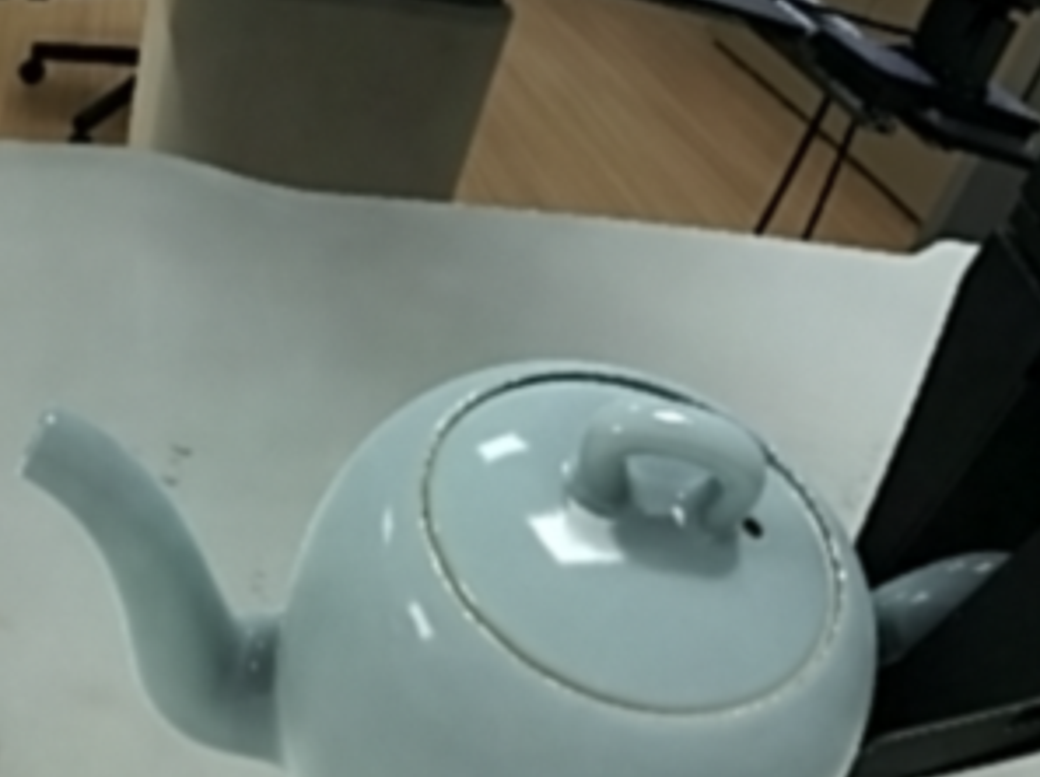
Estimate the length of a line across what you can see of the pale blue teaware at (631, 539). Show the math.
Actual size ≈ 2.8 cm
Endpoints: (587, 695), (671, 403)
Size in pixels = √((671 - 587)² + (695 - 403)²) = 304 px
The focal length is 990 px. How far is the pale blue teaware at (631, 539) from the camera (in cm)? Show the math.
Distance = focal length × actual size / size in pixels = 990 × 2.8 / 304 = 9.1 cm
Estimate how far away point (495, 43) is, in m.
0.81
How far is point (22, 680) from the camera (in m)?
0.17
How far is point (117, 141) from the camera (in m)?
1.77
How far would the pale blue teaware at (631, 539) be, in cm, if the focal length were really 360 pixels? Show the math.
Distance = focal length × actual size / size in pixels = 360 × 2.8 / 304 = 3.3 cm
